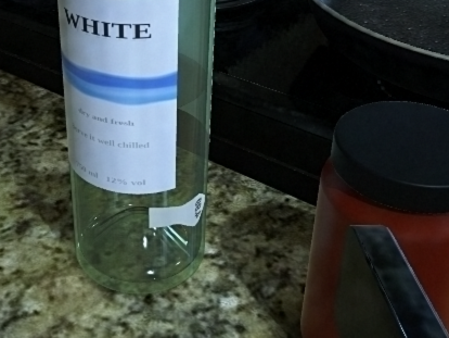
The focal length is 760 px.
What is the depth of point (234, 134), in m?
0.501
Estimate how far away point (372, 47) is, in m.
0.459
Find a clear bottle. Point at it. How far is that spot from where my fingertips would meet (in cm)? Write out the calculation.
Where the fingertips would meet: at (96, 222), depth ≈ 14.5 cm
Clear bottle: at (157, 112), depth ≈ 35.3 cm
Forward = object depth - fingertip depth = 35.3 - 14.5 = 20.8 cm
Right of the fingertips ≈ 2.4 cm
Down from the fingertips ≈ -1.9 cm
Total distance = √(forward² + right² + down²) = √(20.8² + 2.4² + (-1.9)²) = 21.0 cm
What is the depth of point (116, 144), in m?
0.363
